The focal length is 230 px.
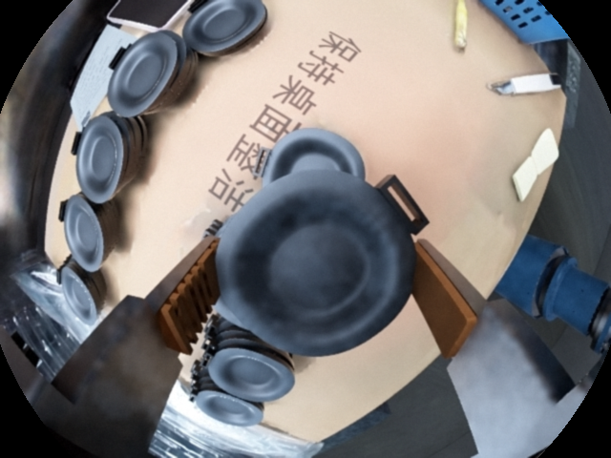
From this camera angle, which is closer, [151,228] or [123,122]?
[123,122]

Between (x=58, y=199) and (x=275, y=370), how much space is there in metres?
0.30

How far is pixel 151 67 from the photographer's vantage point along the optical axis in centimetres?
9.8

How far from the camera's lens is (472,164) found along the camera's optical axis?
0.14m

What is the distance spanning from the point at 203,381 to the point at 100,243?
14.3cm

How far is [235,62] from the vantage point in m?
0.12

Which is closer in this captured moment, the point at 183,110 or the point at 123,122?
the point at 123,122

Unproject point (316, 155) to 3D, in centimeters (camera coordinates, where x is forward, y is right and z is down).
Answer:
(13.6, 0.7, -4.6)

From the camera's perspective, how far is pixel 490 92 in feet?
0.40

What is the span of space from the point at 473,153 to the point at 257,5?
194mm

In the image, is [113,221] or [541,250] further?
[541,250]

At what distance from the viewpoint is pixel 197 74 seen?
12.7cm

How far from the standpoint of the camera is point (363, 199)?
61 mm

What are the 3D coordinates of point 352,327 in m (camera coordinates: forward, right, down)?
(0.071, 0.016, 0.034)

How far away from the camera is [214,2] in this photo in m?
0.10

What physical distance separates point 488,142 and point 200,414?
0.38 metres

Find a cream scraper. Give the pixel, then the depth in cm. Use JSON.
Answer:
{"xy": [542, 156], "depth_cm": 12.3}

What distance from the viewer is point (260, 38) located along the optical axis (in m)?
0.12

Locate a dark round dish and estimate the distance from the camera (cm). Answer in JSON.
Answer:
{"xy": [278, 274], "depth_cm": 7.4}
